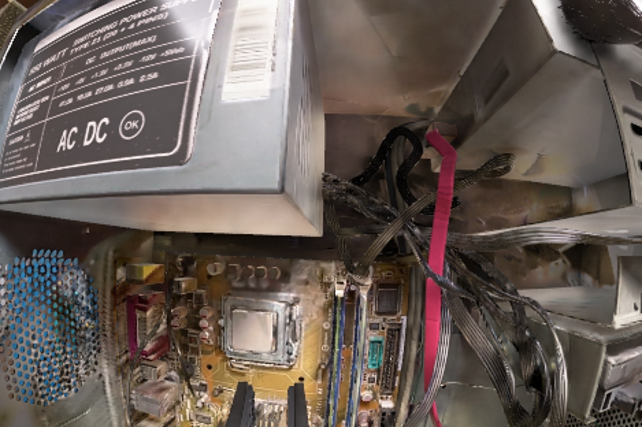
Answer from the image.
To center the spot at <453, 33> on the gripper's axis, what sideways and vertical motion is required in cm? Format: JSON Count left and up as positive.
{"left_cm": -8.8, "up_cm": 16.9}
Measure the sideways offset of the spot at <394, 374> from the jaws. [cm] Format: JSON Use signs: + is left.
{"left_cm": -8.0}
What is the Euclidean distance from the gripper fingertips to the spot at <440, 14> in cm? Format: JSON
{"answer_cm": 19.1}
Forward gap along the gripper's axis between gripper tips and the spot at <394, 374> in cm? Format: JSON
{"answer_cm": 5.5}
